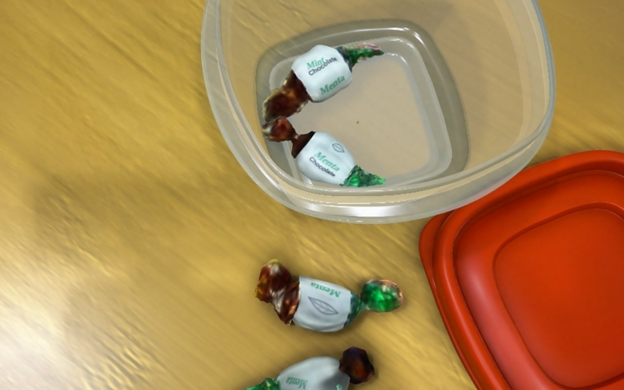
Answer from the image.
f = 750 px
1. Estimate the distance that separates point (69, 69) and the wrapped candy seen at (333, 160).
Approximately 12.7 cm.
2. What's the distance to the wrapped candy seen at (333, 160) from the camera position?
Approximately 30.0 cm.
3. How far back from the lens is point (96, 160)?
Approximately 31.8 cm.
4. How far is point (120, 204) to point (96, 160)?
Approximately 2.3 cm.
